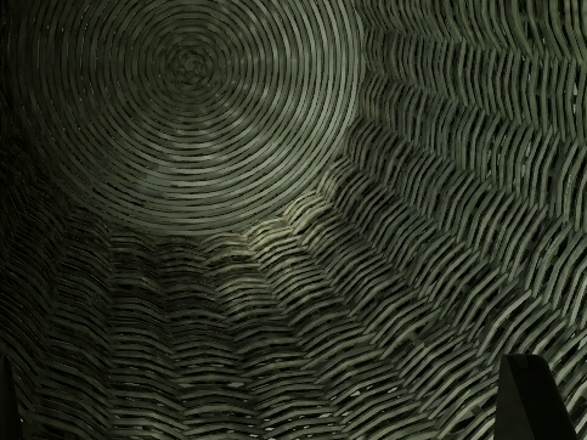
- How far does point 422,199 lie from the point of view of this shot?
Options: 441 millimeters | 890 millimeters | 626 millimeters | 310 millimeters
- 441 millimeters
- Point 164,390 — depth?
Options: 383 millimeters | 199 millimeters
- 383 millimeters
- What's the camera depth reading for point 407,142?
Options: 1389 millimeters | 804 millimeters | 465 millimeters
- 465 millimeters
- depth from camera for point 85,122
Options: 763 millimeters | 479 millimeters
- 479 millimeters
